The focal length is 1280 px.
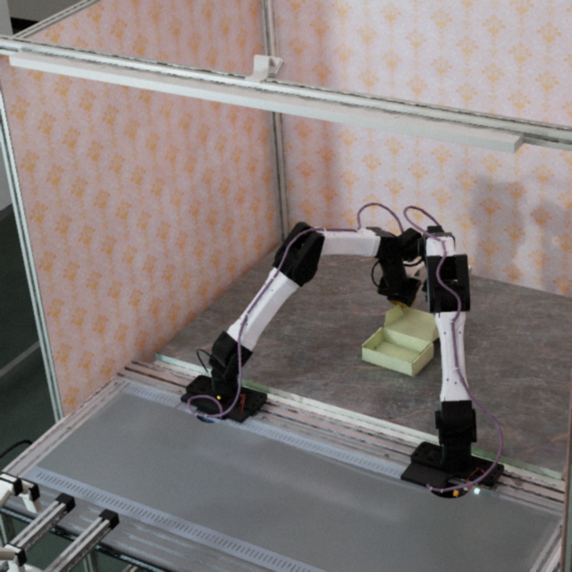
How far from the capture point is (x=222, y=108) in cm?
340.5

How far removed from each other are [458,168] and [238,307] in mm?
700

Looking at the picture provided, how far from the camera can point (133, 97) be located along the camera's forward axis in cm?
305.6

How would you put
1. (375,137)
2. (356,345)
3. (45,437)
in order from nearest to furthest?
(45,437) < (356,345) < (375,137)

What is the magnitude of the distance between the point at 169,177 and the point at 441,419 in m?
0.98

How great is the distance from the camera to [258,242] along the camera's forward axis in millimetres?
3727

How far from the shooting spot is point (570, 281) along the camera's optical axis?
133.61 inches

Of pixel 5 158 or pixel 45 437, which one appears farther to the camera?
pixel 45 437

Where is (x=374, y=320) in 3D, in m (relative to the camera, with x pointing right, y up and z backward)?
(0.234, -0.091, -3.379)

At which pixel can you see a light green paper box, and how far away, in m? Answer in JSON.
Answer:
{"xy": [402, 321], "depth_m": 3.306}

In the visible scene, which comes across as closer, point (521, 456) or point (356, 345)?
point (521, 456)

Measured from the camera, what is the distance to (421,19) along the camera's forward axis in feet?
10.68

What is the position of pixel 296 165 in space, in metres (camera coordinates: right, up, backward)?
(0.030, 0.346, -3.693)

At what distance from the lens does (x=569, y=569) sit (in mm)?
2485

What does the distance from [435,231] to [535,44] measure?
0.52 meters

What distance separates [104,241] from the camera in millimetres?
3083

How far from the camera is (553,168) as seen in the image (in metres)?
3.26

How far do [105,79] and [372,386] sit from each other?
1079 mm
